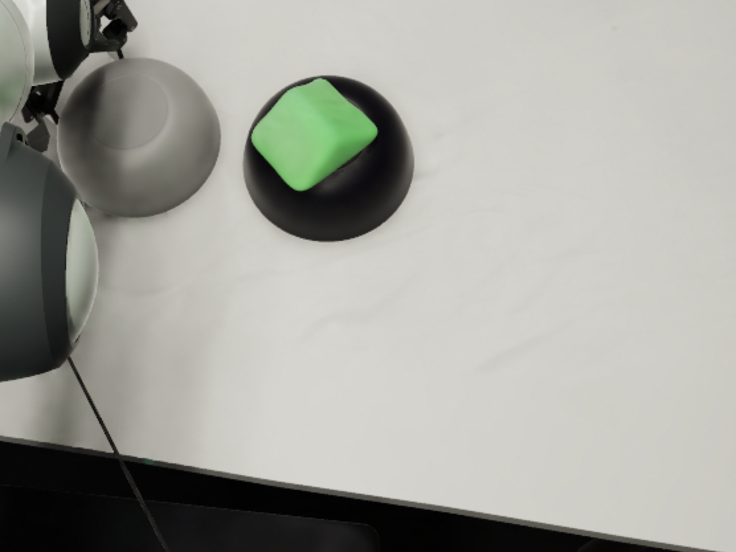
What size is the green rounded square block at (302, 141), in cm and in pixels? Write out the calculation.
Real size ≈ 9.5 cm
Endpoints: (275, 169), (346, 99)
Size in the image = √((346 − 275)² + (169 − 99)²) = 100 px
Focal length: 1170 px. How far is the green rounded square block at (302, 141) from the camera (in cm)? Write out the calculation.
Distance from the camera = focal length × real size ÷ size in the image = 1170 × 9.5 ÷ 100 = 111.2 cm
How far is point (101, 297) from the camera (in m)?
1.13
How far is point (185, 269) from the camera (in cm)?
112.8
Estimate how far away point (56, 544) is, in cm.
98.2
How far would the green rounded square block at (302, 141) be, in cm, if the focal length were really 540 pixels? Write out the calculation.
Distance from the camera = focal length × real size ÷ size in the image = 540 × 9.5 ÷ 100 = 51.3 cm
